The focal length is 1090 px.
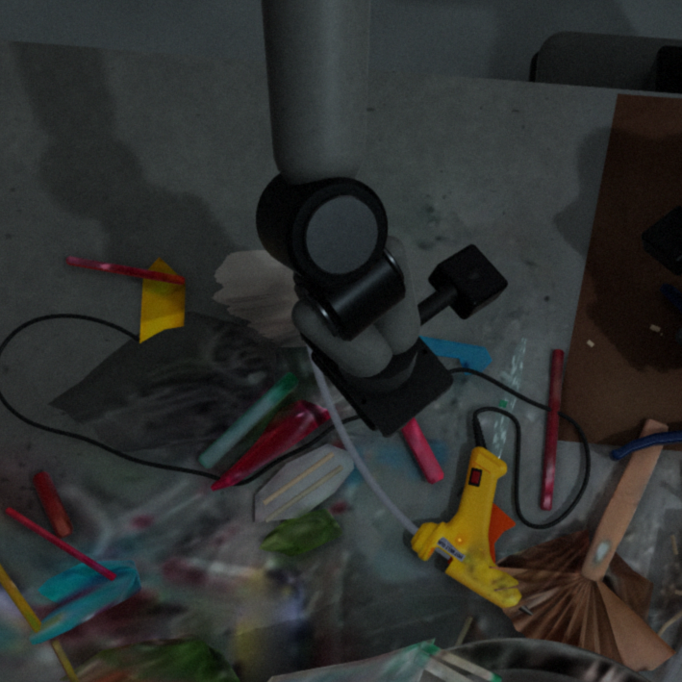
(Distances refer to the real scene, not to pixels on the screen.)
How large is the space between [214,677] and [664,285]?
1.671 feet

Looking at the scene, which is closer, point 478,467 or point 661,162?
point 478,467

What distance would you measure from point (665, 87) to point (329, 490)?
86.0 cm

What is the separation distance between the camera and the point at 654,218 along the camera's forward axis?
972mm

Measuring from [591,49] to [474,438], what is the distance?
0.880m

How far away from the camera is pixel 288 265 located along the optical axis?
2.079 ft

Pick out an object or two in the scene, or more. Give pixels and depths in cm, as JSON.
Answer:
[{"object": "brown paper fan", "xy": [564, 568], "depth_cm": 90.6}, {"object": "yellow hot glue gun", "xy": [467, 558], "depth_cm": 90.2}, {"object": "red tapered wedge", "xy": [301, 419], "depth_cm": 95.2}, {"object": "light blue scraps", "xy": [96, 592], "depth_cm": 92.3}]

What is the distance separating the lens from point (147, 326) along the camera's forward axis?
38.82 inches

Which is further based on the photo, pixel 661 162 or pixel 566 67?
pixel 566 67

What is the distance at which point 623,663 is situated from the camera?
0.871m

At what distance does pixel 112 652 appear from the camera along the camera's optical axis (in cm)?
92.4

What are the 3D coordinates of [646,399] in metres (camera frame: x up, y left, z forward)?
(-0.051, -0.265, 0.939)

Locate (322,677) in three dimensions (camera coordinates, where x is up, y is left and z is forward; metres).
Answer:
(-0.256, 0.014, 0.823)

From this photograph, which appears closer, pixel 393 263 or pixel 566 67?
pixel 393 263

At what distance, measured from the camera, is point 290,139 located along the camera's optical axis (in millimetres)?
604

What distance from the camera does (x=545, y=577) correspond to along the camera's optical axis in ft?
2.970

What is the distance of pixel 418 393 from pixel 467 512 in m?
0.184

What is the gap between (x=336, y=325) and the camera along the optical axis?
675mm
